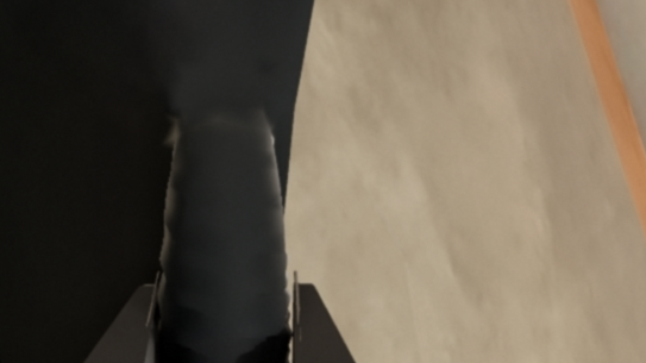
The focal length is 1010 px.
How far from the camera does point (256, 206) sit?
7.4cm

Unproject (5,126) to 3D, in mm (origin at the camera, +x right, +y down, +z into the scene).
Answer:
(-36, -6, 112)

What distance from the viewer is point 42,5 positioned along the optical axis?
0.344 ft

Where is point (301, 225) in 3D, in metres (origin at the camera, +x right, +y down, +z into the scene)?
(-0.005, 0.010, 0.232)

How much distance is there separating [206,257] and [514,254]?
0.822 ft

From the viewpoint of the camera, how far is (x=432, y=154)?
28.8 centimetres

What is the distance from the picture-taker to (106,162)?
9.6 cm

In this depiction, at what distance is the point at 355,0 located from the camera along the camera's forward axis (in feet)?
0.90

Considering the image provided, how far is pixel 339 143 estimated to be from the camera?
0.827ft

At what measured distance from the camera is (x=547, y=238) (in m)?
0.34

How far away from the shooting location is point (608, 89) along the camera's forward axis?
0.42 meters

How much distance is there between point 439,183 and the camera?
287mm

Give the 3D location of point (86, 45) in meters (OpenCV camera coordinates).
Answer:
(-0.023, -0.013, 0.098)
